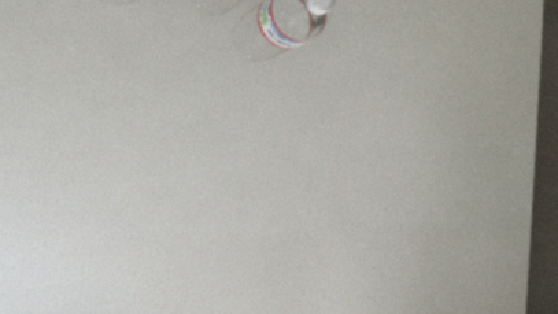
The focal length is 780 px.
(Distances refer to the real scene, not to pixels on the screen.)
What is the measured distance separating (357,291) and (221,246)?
0.19 m

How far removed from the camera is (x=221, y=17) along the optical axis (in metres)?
0.95

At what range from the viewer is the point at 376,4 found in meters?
1.04

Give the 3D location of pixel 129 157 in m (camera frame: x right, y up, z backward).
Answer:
(-0.165, 0.001, -0.889)

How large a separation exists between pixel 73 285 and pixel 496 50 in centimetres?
66.1

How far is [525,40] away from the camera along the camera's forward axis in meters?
1.14

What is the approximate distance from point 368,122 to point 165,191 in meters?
0.28

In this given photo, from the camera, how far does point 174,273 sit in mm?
899

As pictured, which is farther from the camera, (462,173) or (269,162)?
(462,173)

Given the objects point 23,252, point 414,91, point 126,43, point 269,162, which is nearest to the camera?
point 23,252

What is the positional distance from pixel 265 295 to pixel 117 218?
197 millimetres

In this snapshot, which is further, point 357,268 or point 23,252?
point 357,268

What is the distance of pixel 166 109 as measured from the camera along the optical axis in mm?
910

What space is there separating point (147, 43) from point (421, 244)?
0.44 metres

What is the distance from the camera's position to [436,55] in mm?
1072

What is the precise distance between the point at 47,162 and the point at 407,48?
0.49m

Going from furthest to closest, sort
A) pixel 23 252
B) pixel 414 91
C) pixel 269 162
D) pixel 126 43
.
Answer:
pixel 414 91, pixel 269 162, pixel 126 43, pixel 23 252

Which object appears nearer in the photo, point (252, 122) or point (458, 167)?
point (252, 122)

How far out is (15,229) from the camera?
2.743ft

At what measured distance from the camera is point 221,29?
94.5cm

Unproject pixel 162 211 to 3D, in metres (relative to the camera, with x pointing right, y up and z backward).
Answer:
(-0.130, -0.061, -0.899)

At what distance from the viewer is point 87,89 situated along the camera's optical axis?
2.873ft

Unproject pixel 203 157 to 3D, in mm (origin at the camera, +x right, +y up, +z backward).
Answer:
(-87, 1, -923)
